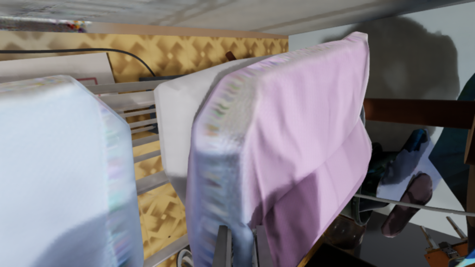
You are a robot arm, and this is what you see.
For the fingertips to be even with the grey iron cord, the arm must advance 229 mm.
Centering the tool tip on the grey iron cord calls for a sideways translation of 227 mm right.
